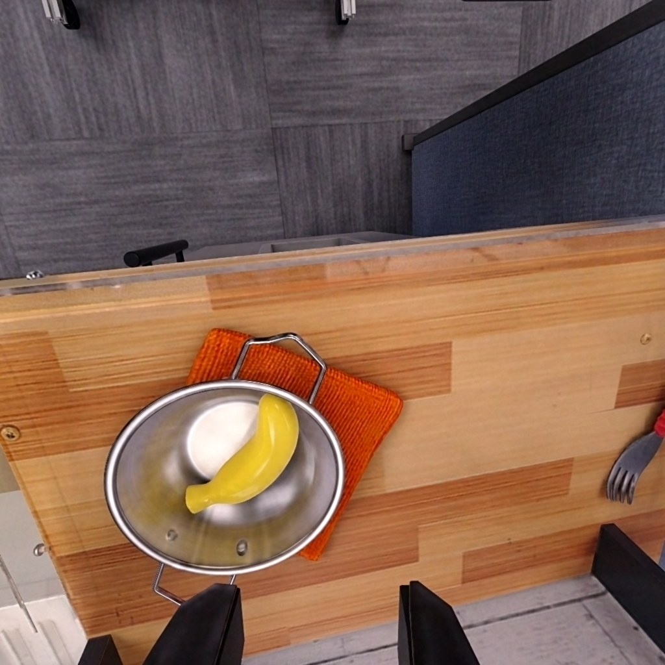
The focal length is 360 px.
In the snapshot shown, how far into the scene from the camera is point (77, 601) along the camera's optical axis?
200 mm

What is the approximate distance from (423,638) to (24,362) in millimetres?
182

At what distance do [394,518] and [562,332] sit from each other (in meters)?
0.147

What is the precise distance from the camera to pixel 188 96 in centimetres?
63.6

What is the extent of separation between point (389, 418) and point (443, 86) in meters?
0.757

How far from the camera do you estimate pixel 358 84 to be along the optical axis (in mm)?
674

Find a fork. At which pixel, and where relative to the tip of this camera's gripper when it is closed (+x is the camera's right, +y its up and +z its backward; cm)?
[639,457], offset (20.6, -1.3, -14.7)

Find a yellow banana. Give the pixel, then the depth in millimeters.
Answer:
(256, 460), 157 millimeters

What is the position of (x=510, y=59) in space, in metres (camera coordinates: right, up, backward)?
(0.350, 0.538, -0.704)

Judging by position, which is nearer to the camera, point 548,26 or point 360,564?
point 360,564

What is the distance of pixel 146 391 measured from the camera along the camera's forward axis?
0.557 feet

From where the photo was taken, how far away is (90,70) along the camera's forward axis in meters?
0.603

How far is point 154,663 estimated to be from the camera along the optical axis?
7.0 cm

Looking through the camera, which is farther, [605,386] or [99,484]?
[605,386]

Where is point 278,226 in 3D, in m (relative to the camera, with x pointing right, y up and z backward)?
(-0.110, 0.215, -0.727)

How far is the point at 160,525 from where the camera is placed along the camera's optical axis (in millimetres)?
163

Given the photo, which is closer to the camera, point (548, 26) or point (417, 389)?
point (417, 389)

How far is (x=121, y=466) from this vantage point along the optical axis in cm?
14.3

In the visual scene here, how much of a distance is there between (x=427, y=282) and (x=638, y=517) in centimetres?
24.9
